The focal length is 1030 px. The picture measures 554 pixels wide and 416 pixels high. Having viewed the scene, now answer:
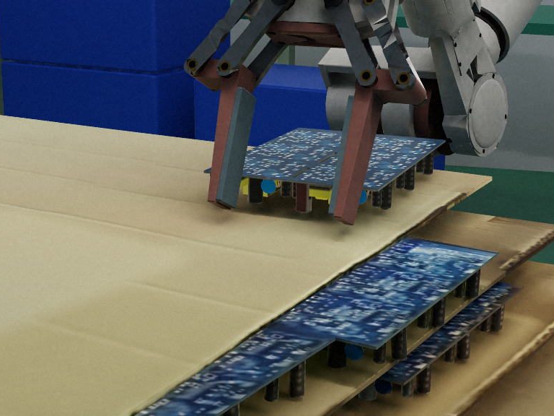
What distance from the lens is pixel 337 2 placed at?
0.501m

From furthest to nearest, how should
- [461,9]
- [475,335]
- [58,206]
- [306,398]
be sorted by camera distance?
[461,9] > [58,206] > [475,335] > [306,398]

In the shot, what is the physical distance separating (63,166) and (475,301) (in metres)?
0.280

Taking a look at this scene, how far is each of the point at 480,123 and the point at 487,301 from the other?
300 millimetres

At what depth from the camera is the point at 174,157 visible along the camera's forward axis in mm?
667

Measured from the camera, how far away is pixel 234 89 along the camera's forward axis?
519 millimetres

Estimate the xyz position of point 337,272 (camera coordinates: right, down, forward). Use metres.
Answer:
(0.026, 0.028, 0.448)

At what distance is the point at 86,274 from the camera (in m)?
0.440

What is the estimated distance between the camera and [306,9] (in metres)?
0.513

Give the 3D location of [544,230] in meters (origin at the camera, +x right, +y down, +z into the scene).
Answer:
(0.153, 0.013, 0.590)

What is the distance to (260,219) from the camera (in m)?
0.526

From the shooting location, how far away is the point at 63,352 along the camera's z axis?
1.169ft

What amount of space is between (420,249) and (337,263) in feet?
0.164

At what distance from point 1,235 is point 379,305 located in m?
0.193

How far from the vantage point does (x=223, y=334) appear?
0.378 m

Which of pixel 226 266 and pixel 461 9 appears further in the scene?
pixel 461 9

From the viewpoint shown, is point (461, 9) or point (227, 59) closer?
point (227, 59)

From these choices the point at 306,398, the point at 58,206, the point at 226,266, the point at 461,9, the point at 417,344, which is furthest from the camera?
the point at 461,9

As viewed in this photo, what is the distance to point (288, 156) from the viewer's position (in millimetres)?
574

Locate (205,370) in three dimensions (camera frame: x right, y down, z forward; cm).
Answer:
(-2.5, 5.6, 35.2)

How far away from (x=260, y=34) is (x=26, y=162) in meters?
0.208

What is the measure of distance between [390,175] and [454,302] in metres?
0.088

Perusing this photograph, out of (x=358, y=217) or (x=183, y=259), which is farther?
(x=358, y=217)
